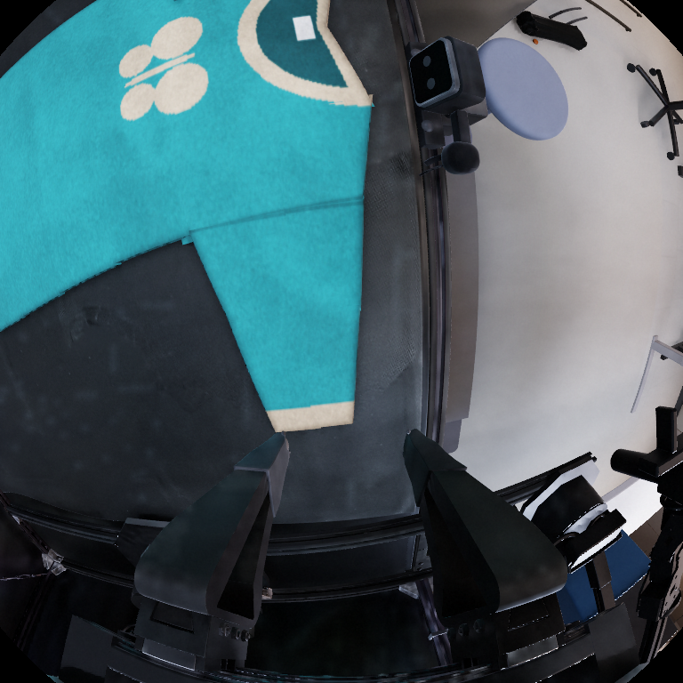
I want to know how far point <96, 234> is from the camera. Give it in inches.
6.6 in
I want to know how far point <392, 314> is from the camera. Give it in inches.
8.8 in
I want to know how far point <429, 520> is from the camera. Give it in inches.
3.6 in
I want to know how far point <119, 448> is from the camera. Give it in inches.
9.6 in
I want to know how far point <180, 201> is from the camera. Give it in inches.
6.8 in
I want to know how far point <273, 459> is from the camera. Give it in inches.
4.0 in
